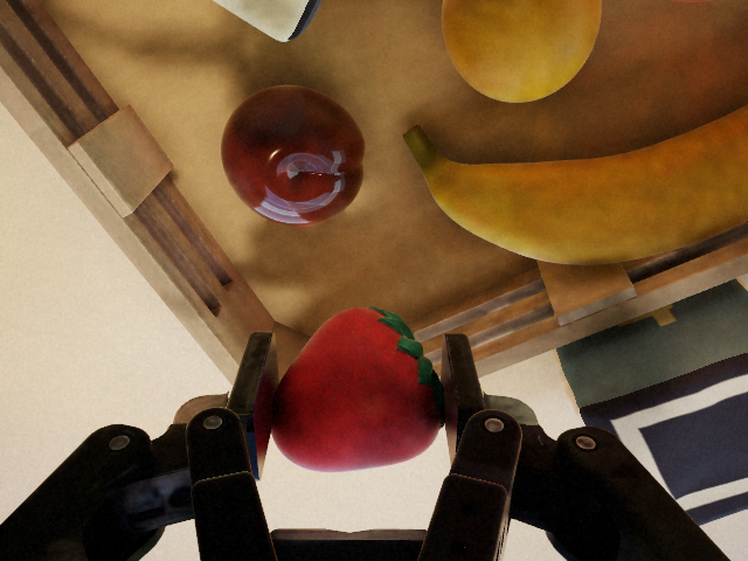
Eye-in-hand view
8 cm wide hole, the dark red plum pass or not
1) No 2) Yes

2)

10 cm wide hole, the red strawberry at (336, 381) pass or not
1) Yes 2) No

1)

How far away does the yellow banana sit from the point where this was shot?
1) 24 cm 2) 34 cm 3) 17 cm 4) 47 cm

1)

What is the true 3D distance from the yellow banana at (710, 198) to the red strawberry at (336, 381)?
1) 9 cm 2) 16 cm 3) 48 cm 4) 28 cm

2)

